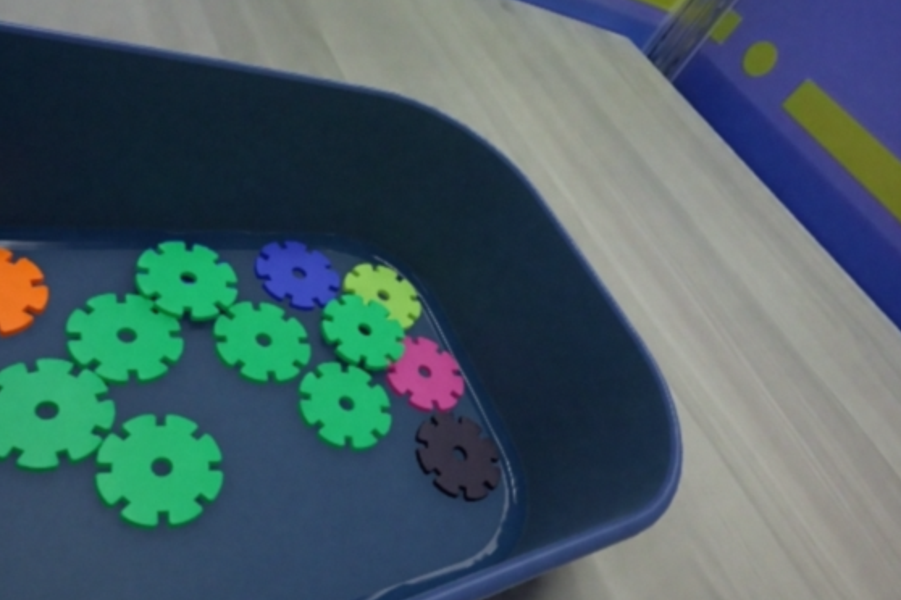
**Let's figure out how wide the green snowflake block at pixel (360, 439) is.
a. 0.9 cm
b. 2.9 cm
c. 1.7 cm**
b

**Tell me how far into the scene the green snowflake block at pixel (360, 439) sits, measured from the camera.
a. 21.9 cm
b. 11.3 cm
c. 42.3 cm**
a

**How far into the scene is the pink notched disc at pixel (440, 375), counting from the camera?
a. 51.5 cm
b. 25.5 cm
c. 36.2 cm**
b

